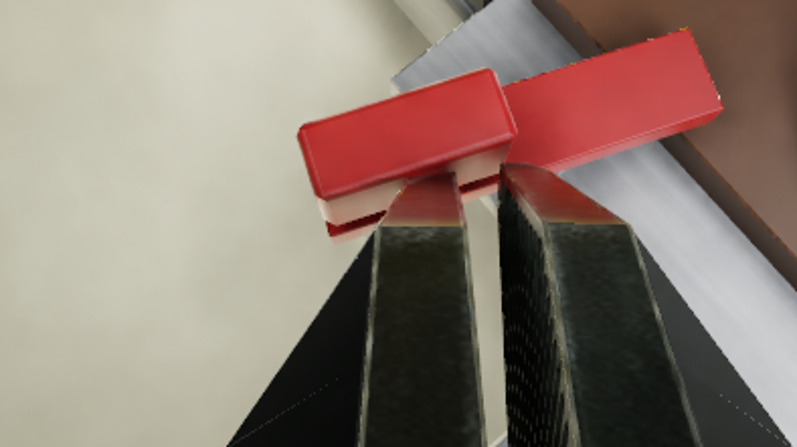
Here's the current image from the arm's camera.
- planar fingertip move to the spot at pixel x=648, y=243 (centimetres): 2 right / 1 down
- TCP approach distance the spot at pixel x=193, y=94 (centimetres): 5
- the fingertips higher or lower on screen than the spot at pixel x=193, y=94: lower
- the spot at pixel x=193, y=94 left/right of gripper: left
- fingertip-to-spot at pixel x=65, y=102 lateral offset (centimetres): 6 left
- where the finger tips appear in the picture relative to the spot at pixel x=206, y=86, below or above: below
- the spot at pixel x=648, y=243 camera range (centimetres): 12
